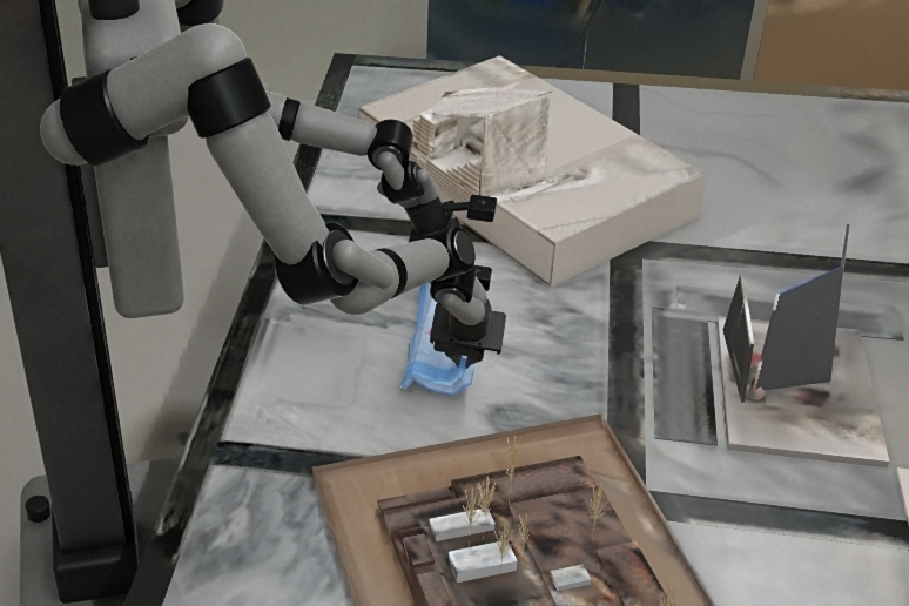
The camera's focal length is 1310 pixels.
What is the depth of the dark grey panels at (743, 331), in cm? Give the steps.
Physical span ≈ 31.6 cm
Endpoints: (651, 321), (863, 345)
Span in the image = √((863 − 651)² + (345 − 321)²) = 213 px
Distance = focal length × physical span ÷ span in the image = 1310 × 31.6 ÷ 213 = 194.3 cm
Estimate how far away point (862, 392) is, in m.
1.92
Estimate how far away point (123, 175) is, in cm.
160.1
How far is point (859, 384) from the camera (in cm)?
193.3
